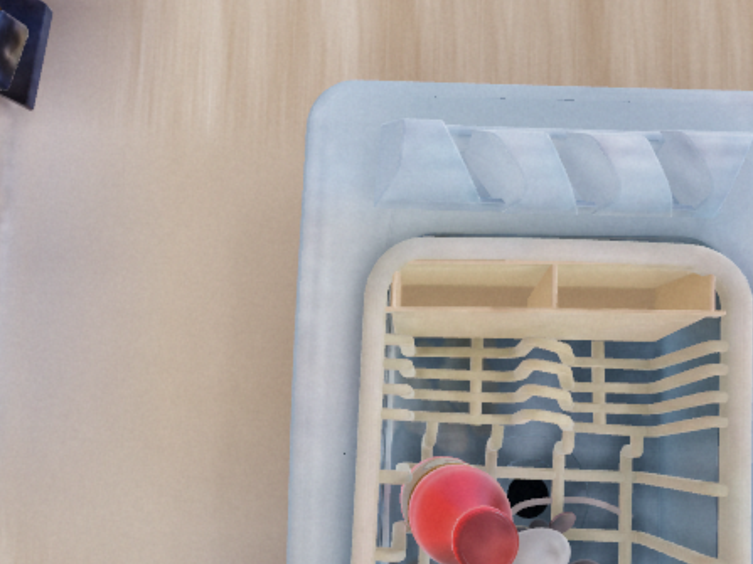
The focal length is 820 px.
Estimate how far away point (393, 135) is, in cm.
28.6
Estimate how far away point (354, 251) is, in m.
0.295
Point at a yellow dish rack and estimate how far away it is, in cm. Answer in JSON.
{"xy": [550, 293], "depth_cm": 28.5}
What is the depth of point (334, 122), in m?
0.299
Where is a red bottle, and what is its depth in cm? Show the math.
Location: (447, 487)
Opposite edges: (438, 562), (483, 471)
Span in the image = sqrt((483 - 438)^2 + (562 - 471)^2) = 102 px
True span: about 3.3 cm
Distance from the camera = focal length * true span / span in the image = 820 * 3.3 / 102 = 26.5 cm
